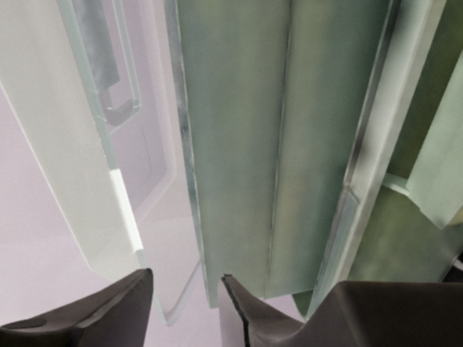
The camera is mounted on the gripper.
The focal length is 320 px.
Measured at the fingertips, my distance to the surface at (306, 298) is 19.4 cm.
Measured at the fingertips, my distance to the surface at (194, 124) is 6.9 cm.
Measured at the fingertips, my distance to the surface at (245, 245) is 9.5 cm.
